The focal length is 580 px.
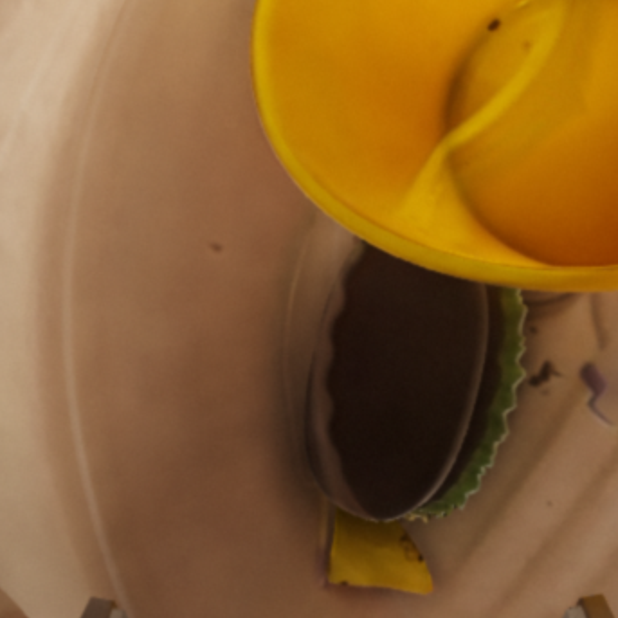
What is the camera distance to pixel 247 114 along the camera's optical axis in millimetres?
186

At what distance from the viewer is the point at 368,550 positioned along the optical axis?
221 millimetres

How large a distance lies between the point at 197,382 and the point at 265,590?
78 millimetres

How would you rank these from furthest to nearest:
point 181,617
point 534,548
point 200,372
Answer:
point 534,548 → point 200,372 → point 181,617

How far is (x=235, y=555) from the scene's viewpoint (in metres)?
0.182

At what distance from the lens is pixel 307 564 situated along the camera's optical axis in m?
0.214

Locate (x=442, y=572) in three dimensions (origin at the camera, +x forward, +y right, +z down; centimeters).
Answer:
(22.3, 5.4, 11.1)

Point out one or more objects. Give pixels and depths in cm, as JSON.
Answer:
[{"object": "brown scrub brush", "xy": [449, 373], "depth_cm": 19.0}, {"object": "yellow plastic bucket", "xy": [550, 116], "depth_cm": 20.8}]

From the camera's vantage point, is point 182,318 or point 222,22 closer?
point 222,22

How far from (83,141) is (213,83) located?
4.9 centimetres

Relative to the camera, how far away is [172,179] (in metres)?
0.163

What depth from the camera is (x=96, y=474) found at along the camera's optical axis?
14.2cm

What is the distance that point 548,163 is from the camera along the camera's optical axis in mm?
208

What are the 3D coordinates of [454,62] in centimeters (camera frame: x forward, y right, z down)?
(22.6, 6.2, -10.4)

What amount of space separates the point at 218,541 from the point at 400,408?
0.077 metres

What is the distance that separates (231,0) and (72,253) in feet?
0.281

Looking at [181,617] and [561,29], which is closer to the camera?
[181,617]

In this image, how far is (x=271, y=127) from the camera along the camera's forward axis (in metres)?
0.139
